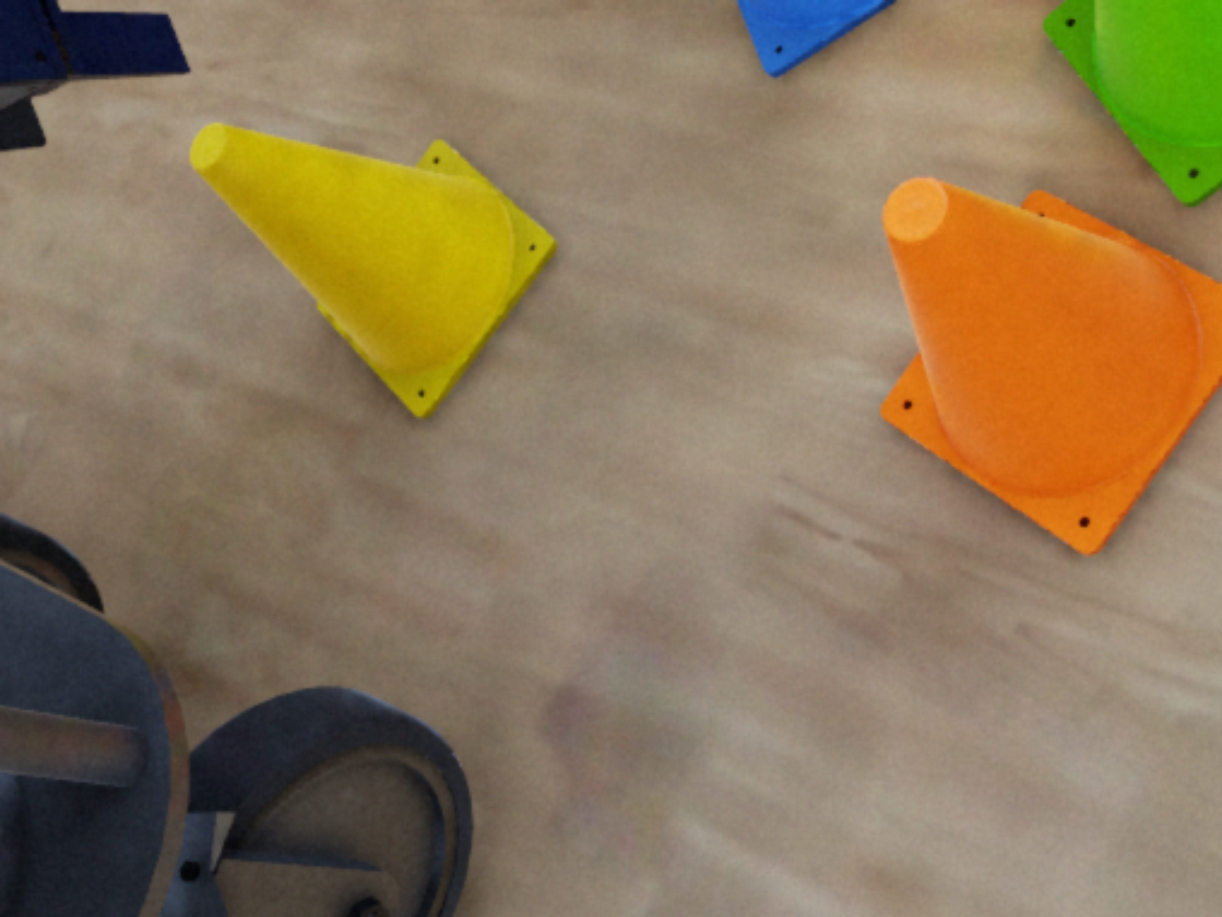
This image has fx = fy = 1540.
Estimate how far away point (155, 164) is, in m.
1.072
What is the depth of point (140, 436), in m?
1.008
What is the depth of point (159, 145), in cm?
107.4
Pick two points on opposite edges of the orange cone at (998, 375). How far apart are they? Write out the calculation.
Physical size: about 12.9 cm
Edges: (942, 459), (1103, 221)
Size in the image = sqrt((1103 - 942)^2 + (459 - 221)^2) = 287 px
